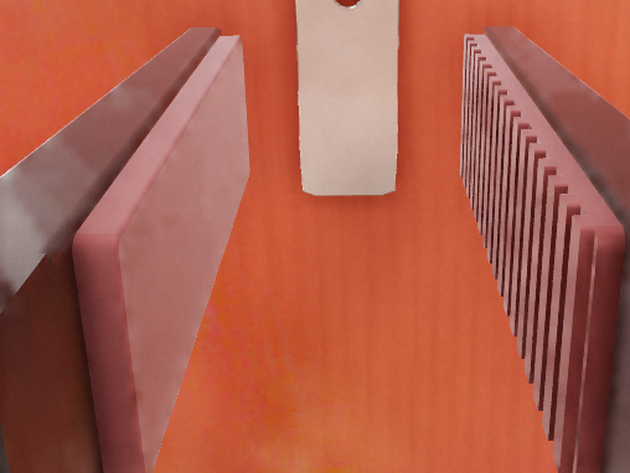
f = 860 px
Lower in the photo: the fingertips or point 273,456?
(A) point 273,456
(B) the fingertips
(A)
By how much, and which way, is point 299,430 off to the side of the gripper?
Left: 1.3 cm.
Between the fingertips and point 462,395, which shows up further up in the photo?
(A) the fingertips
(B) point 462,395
(A)
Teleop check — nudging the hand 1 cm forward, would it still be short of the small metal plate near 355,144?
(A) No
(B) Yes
(B)
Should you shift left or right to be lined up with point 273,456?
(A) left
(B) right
(A)
